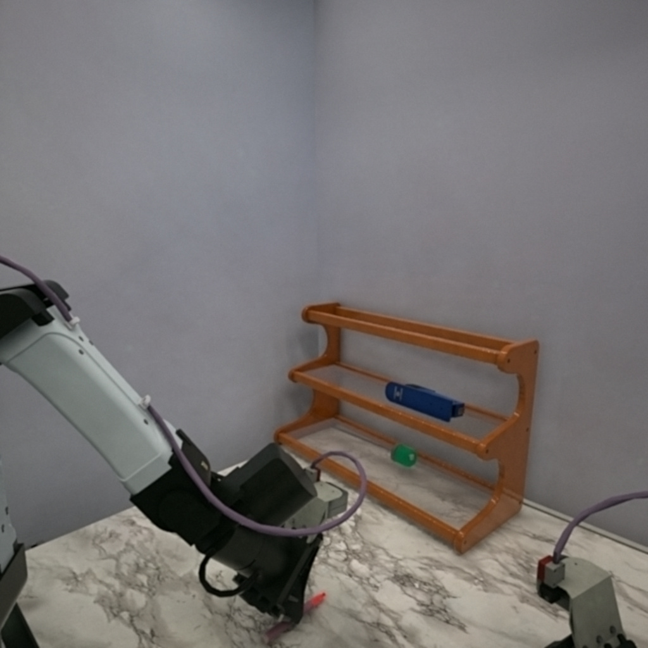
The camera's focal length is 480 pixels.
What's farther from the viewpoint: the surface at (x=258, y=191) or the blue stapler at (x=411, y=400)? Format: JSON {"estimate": "surface at (x=258, y=191)"}
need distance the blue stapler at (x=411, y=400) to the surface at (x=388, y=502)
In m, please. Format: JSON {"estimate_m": 0.18}
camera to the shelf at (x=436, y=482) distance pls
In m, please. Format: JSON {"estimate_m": 0.89}
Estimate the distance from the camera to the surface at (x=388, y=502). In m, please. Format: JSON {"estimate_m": 0.83}
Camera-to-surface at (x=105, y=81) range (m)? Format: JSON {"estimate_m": 0.79}
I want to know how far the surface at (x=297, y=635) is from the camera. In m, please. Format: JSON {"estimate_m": 0.58}
